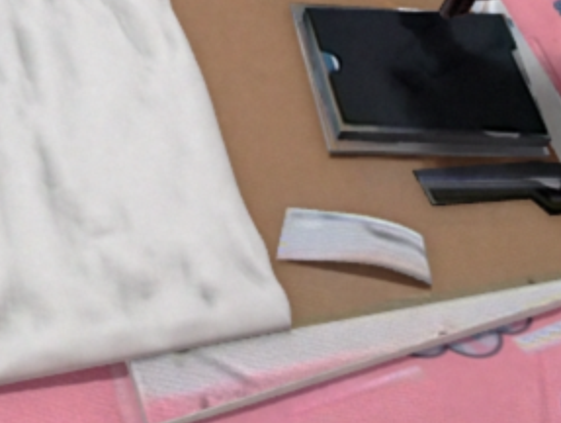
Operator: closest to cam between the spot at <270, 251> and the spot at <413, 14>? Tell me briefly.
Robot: Looks like the spot at <270, 251>.
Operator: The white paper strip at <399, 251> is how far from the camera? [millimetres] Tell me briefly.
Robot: Estimated at 796 mm.
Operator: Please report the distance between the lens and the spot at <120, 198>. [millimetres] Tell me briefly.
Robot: Looks like 754 mm.
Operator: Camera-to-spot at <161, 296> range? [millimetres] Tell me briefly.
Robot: Roughly 714 mm from the viewpoint.
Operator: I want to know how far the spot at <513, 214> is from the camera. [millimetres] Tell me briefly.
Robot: Depth: 866 mm.
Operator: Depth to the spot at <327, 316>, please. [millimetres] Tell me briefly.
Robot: That's 758 mm.
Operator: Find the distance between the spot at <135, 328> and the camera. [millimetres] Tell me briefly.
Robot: I'd say 694 mm.
